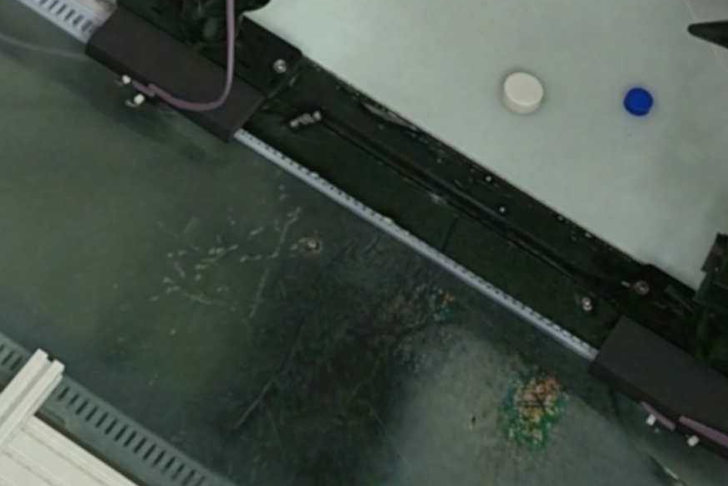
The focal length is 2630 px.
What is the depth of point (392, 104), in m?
2.770
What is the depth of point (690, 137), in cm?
280.2
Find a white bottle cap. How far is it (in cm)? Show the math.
Pixel: (512, 94)
Edges: (504, 84), (539, 102)
Apparent size = √((539 − 504)² + (102 − 84)²) = 39 px
Real size ≈ 4.2 cm
Depth = focal length × real size ÷ apparent size = 2630 × 4.2 ÷ 39 = 283.2 cm
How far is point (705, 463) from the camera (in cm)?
256.0
